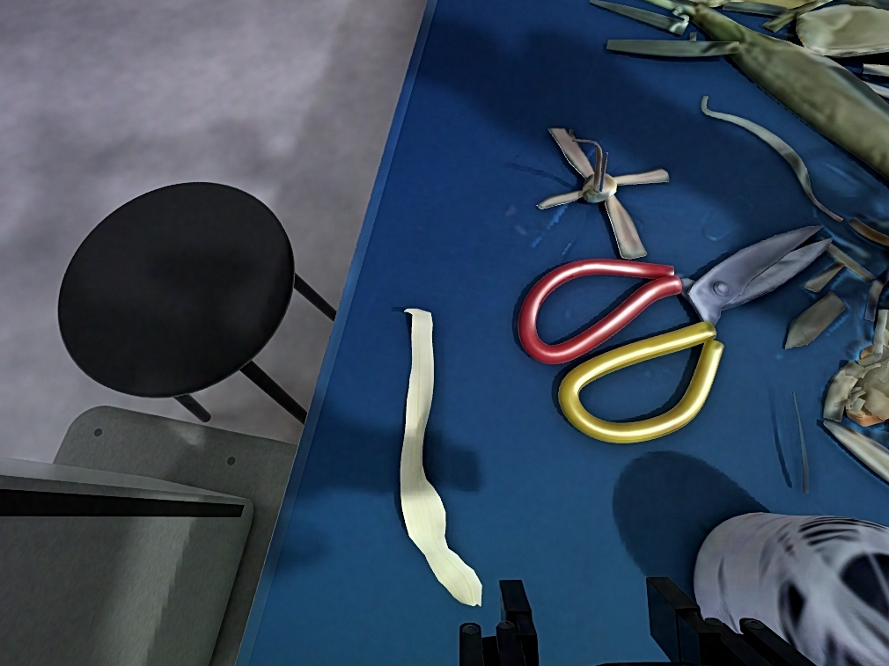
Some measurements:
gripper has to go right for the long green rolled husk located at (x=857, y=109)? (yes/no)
yes
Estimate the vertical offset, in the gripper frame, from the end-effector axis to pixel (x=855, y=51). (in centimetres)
up by 29.9
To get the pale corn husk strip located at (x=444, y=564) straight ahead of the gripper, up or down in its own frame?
down
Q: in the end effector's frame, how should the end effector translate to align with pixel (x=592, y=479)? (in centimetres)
right by 3.8, up by 1.1
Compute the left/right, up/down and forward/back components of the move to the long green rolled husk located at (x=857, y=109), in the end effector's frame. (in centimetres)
right by 24.2, up by 24.7, forward by 17.5
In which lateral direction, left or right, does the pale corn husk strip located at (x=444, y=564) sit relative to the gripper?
left
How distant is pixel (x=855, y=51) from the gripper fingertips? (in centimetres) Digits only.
43.8
